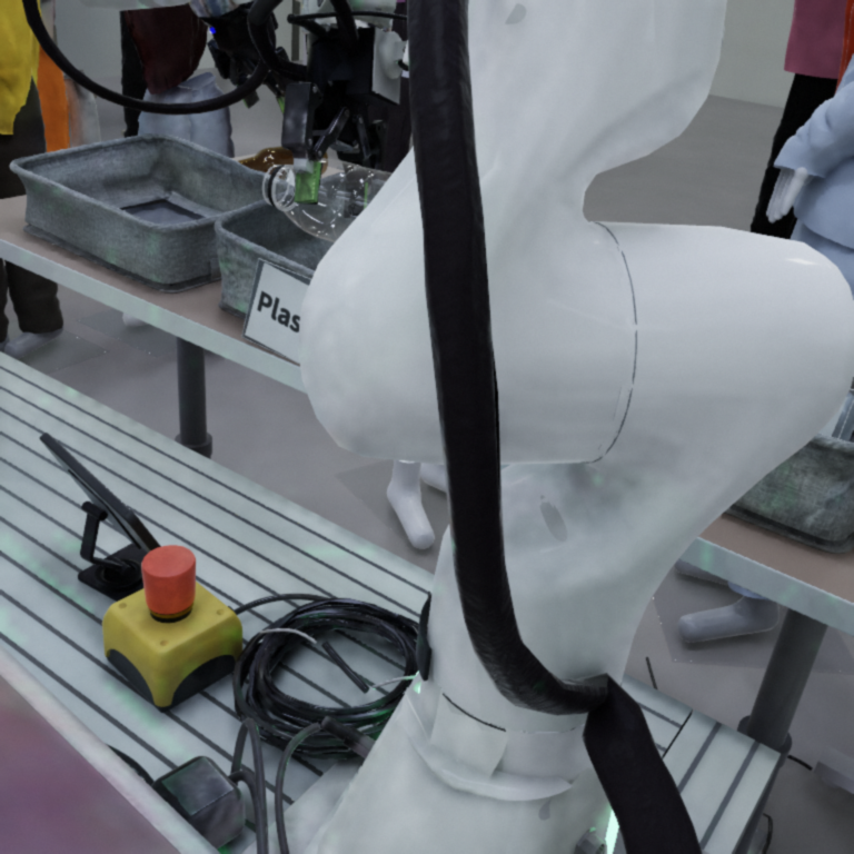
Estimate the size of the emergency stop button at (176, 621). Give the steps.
True span ~ 9.2 cm
Edge pixels: (113, 666), (213, 596)
Span in the image = sqrt((213 - 113)**2 + (666 - 596)**2) = 122 px
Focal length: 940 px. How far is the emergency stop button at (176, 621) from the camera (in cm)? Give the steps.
Distance = focal length * true span / span in the image = 940 * 9.2 / 122 = 70.9 cm
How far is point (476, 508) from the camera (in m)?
0.30
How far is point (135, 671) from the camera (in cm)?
68.7
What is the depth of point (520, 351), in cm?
37.2
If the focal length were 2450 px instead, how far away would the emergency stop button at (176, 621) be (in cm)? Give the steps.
Distance = focal length * true span / span in the image = 2450 * 9.2 / 122 = 184.8 cm
